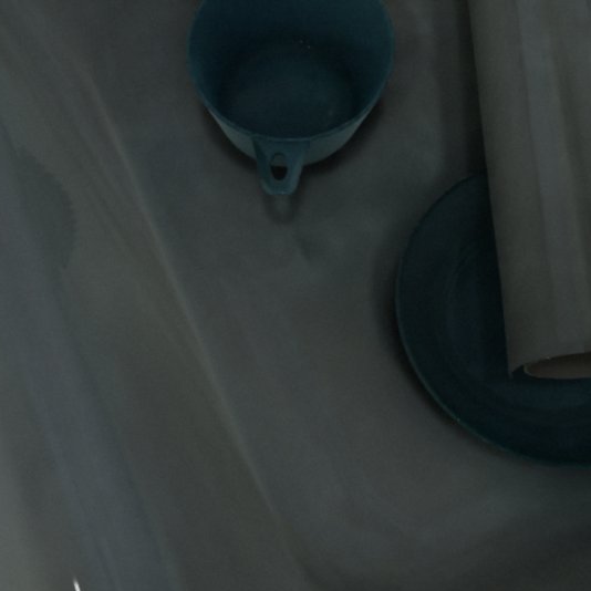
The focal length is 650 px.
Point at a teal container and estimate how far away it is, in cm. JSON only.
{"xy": [260, 95], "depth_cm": 34.6}
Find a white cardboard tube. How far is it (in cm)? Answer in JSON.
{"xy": [532, 190], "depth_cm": 25.6}
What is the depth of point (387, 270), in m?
0.323
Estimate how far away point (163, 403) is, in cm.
18.4
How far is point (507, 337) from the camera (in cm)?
26.4
